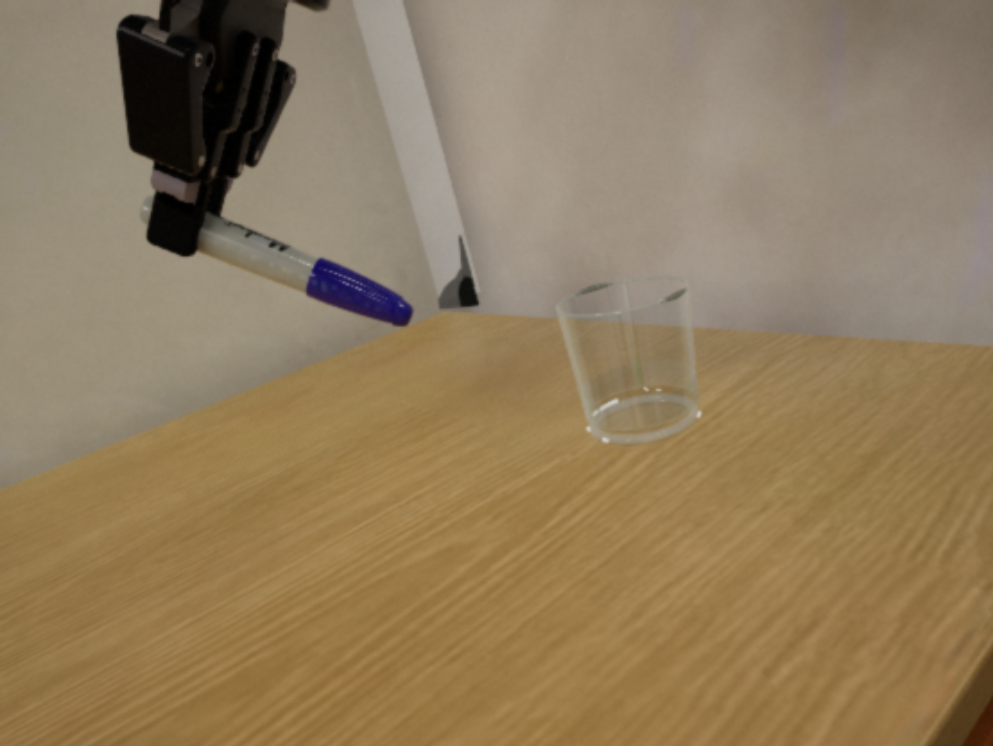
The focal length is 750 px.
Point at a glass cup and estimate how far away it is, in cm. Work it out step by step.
Location: (655, 348)
Endpoints: (573, 373), (695, 351)
Span in the image = √((695 − 573)² + (373 − 351)²) = 124 px
Real span ≈ 7.5 cm
Depth = focal length × real span ÷ span in the image = 750 × 7.5 ÷ 124 = 45.4 cm
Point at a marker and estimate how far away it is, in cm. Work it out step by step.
Location: (328, 278)
Endpoints: (200, 230), (395, 309)
Span in the image = √((395 − 200)² + (309 − 230)²) = 210 px
Real span ≈ 9.9 cm
Depth = focal length × real span ÷ span in the image = 750 × 9.9 ÷ 210 = 35.4 cm
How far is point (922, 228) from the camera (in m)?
0.552
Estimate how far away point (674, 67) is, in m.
0.643
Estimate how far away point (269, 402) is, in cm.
73.3
